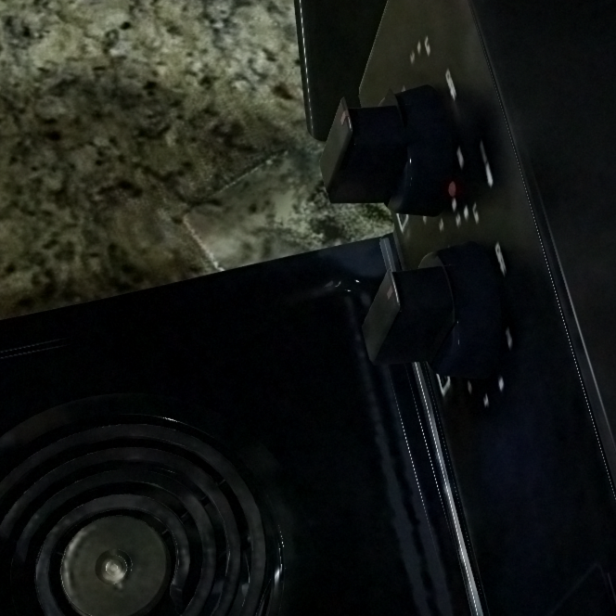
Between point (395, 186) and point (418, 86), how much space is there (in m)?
0.039

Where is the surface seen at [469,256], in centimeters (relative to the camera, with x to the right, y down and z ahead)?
(5.7, -1.8, 58.7)

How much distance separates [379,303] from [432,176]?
0.056 meters

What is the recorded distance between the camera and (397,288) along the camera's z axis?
57.2cm

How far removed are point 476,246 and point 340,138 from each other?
0.217 ft

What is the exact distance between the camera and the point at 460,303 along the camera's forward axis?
57.6cm

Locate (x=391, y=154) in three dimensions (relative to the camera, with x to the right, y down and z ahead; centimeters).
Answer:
(3.1, -5.6, 61.1)

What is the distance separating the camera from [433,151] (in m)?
0.608

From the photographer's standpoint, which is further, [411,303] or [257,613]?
[257,613]

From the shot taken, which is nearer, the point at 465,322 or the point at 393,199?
the point at 465,322

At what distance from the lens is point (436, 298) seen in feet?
1.885

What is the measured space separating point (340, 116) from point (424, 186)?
4.0cm

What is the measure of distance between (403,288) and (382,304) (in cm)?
1.4

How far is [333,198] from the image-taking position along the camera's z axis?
64.1cm

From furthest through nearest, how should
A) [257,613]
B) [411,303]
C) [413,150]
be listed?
1. [257,613]
2. [413,150]
3. [411,303]

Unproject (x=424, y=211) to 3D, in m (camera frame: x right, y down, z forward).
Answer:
(0.044, -0.036, 0.626)

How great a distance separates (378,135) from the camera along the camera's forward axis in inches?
23.79

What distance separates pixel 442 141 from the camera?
23.96 inches

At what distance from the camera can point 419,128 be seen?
609 mm

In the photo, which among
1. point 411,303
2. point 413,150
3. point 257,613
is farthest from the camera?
point 257,613

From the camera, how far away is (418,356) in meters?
0.607

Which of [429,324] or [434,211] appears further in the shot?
[434,211]

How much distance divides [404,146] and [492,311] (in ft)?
0.240
